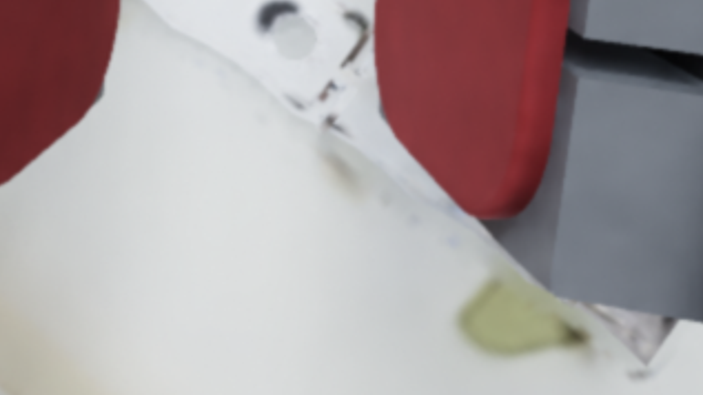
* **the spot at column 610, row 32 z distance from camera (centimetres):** 10
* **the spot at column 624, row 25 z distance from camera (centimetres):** 10
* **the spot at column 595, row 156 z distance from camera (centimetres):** 11
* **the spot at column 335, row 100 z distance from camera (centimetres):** 18
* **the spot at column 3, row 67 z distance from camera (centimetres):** 11
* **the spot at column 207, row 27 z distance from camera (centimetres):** 18
